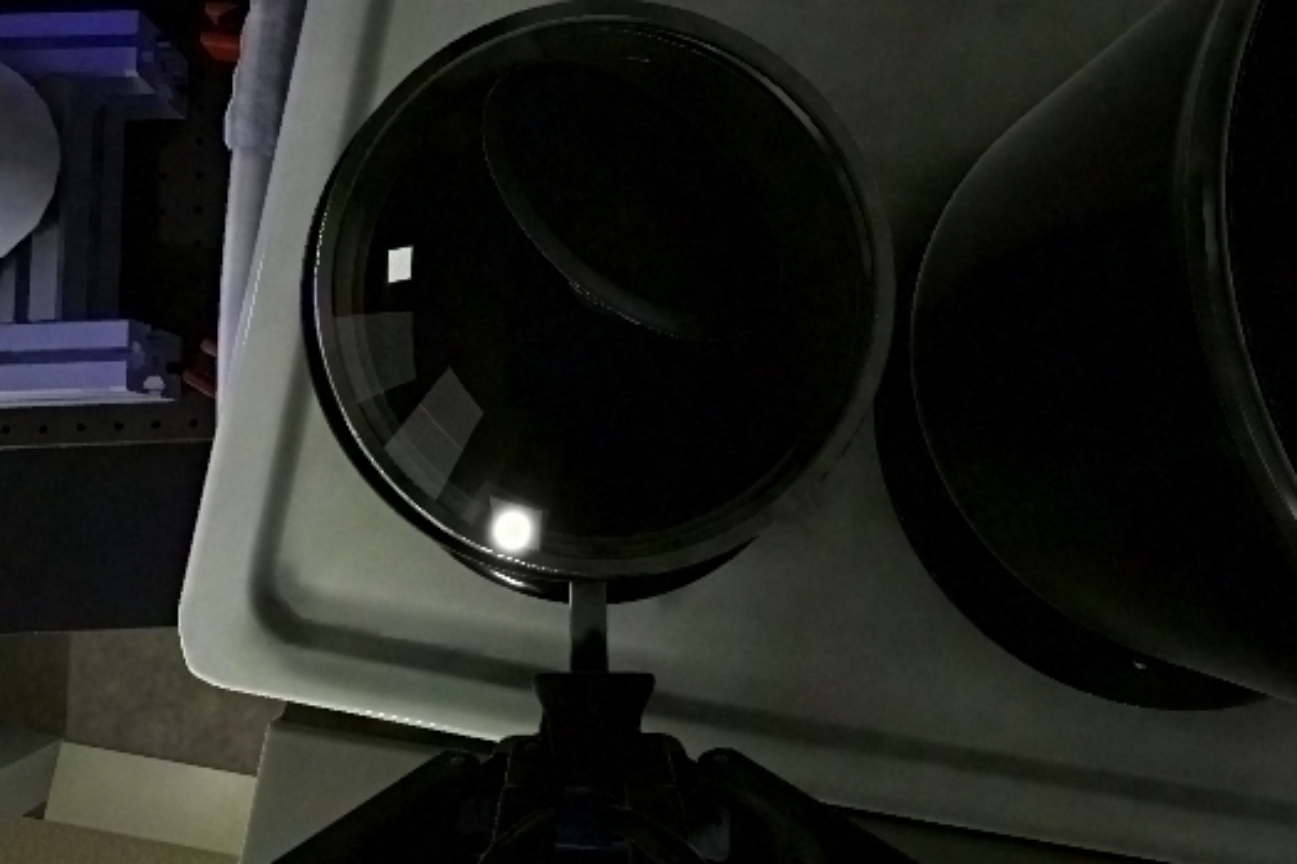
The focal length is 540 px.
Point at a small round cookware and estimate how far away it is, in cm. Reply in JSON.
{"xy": [570, 367], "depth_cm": 12.5}
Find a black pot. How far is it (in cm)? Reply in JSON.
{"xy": [1110, 394], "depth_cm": 12.4}
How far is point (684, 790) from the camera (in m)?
0.135
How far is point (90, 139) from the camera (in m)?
0.358
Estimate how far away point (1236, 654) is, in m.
0.133
